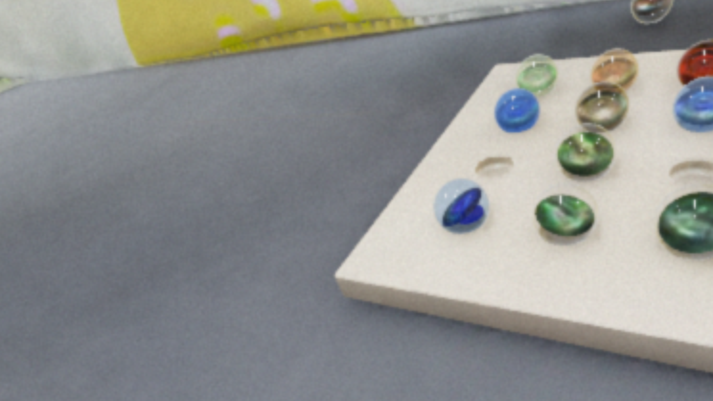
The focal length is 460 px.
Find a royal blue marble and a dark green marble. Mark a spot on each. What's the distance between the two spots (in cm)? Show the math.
Royal blue marble: pixel (455, 198), depth ~ 10.6 cm
Dark green marble: pixel (566, 208), depth ~ 9.4 cm
Difference across the image ~ 2.2 cm
Depth difference = 10.6 - 9.4 = 1.2 cm
Distance = sqrt(difference across the image**2 + depth difference**2) = sqrt(2.2**2 + 1.2**2) = 2.5 cm
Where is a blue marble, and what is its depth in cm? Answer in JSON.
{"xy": [516, 106], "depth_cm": 13.6}
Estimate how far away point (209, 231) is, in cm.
15.7
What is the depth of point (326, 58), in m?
0.287
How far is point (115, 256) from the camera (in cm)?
16.0
